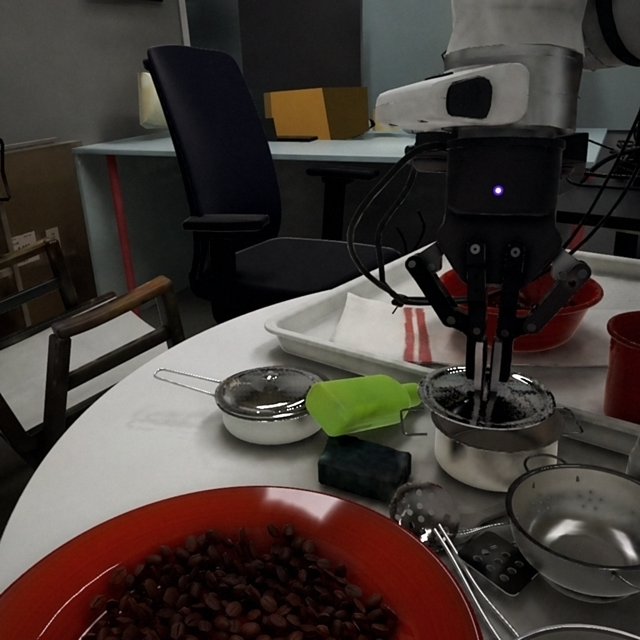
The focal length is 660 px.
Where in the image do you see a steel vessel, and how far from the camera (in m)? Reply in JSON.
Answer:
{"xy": [602, 505], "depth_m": 0.422}

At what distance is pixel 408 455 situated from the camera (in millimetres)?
484

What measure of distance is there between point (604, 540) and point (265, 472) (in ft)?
0.774

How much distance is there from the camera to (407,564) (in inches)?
14.90

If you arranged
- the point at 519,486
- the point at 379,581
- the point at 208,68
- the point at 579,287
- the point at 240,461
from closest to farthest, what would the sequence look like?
the point at 379,581 < the point at 519,486 < the point at 579,287 < the point at 240,461 < the point at 208,68

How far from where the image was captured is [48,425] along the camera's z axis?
3.948 ft

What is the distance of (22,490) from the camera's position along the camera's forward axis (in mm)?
1720

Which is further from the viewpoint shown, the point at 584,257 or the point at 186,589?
the point at 584,257

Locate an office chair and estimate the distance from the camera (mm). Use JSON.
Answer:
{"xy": [239, 229], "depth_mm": 1667}

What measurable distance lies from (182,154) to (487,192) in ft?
4.605

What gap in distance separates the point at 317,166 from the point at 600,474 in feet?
5.949

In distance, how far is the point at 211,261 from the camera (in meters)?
1.764

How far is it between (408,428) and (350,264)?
4.347 feet

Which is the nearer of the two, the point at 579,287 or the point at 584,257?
the point at 579,287

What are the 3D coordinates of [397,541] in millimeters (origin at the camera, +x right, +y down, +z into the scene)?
(46, 131, 394)

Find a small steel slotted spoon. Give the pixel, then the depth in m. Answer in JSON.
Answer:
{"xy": [444, 497], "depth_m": 0.434}

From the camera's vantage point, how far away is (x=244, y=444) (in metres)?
0.540

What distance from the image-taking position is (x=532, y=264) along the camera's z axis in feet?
1.469

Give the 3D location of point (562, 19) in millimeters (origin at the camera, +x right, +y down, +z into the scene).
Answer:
(146, -180, 399)

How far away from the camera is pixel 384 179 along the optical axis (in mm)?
490
